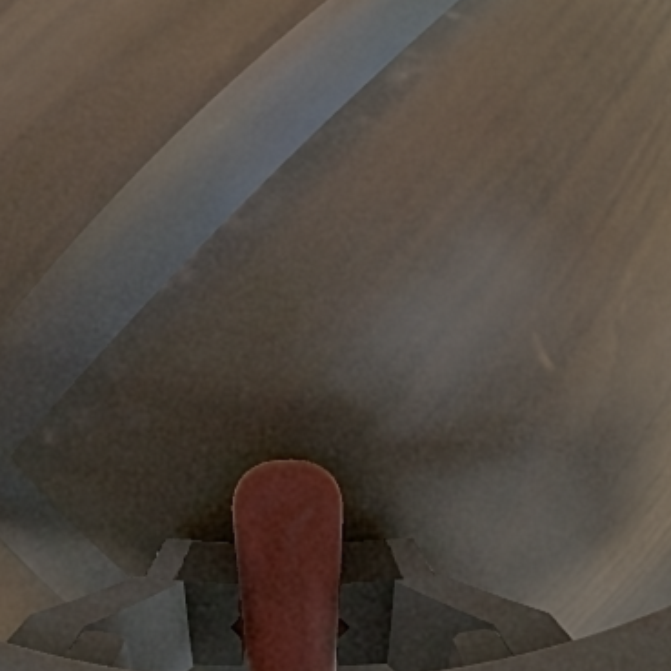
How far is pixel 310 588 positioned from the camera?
0.222 ft

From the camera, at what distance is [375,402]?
89 mm

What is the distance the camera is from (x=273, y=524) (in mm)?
66

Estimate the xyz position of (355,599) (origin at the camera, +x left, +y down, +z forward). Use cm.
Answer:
(-0.4, 4.1, 6.9)

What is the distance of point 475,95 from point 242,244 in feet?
0.177

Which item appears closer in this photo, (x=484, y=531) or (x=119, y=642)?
(x=119, y=642)

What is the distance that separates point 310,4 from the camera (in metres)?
0.080

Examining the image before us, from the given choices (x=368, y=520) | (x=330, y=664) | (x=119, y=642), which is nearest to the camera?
(x=119, y=642)

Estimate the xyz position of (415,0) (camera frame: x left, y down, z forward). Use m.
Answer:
(-0.018, -0.067, 0.082)

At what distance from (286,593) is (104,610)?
0.026 meters

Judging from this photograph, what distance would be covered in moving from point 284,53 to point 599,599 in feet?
0.474

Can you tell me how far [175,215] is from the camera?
8.1cm

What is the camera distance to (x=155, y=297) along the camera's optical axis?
8.2cm

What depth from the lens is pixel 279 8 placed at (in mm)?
79

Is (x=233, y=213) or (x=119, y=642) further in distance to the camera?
(x=233, y=213)

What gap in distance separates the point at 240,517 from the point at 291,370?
0.028m

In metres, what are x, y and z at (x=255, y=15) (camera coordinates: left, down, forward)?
(0.014, -0.061, 0.079)

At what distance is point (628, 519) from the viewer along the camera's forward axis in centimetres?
10.0

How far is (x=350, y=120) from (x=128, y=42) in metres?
0.046

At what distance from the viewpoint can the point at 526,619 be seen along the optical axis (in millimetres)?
53

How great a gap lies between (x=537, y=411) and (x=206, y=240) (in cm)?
7.2

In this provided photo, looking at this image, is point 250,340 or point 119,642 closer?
point 119,642

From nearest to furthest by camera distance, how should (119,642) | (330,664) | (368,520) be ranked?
1. (119,642)
2. (330,664)
3. (368,520)
